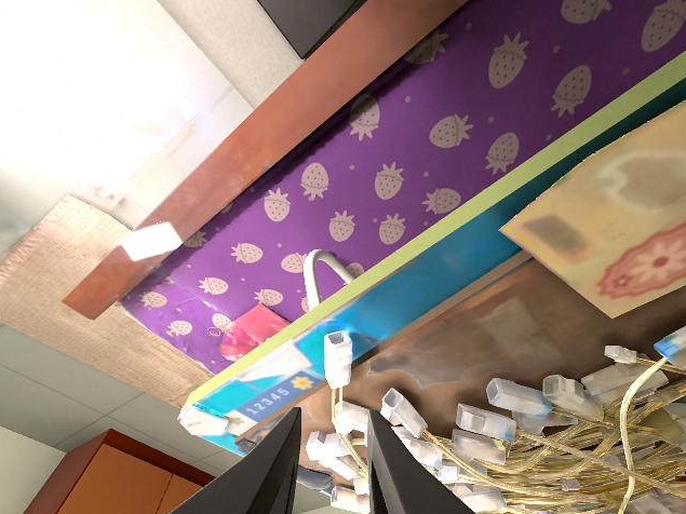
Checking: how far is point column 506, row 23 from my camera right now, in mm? 298 millimeters
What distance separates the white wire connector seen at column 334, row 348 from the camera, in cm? 13.0 centimeters
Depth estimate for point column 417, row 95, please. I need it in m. 0.334 meters
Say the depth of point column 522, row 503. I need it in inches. 7.0 inches
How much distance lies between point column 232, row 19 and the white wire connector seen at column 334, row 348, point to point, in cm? 60.1 centimeters
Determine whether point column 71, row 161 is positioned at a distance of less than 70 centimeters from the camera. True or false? false
